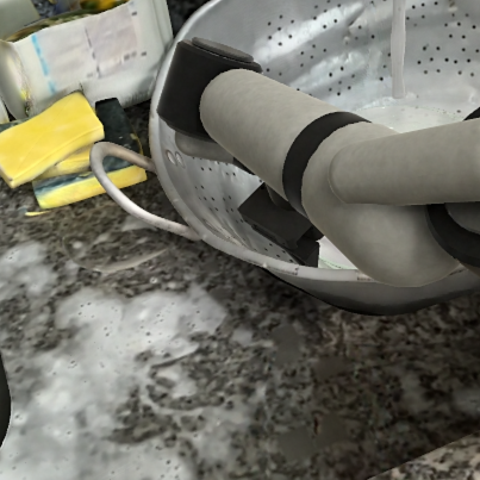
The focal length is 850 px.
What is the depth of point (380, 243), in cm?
40.0
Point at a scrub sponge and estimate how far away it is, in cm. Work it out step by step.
Position in the image: (73, 181)
Edges: (65, 173), (71, 202)
Apparent span = √((71 − 65)² + (202 − 173)²) = 30 px
Actual span ≈ 2.7 cm
Distance = focal length × actual span ÷ apparent span = 850 × 2.7 ÷ 30 = 76.5 cm
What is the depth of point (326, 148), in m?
0.441
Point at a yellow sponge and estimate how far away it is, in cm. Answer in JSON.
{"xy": [11, 156], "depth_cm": 78.9}
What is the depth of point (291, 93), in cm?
50.7
